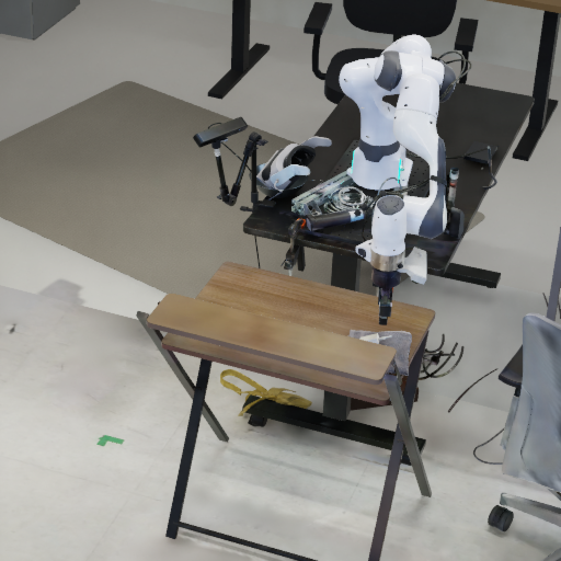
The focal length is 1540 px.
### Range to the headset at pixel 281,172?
That's 448 cm.

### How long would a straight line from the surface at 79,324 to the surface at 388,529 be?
Just about 143 cm.

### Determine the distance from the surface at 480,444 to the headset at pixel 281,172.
Close to 112 cm.

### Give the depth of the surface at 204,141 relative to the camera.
It's roughly 423 cm from the lens.

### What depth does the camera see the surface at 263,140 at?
442 cm, roughly.

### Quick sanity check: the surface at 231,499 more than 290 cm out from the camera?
Yep.

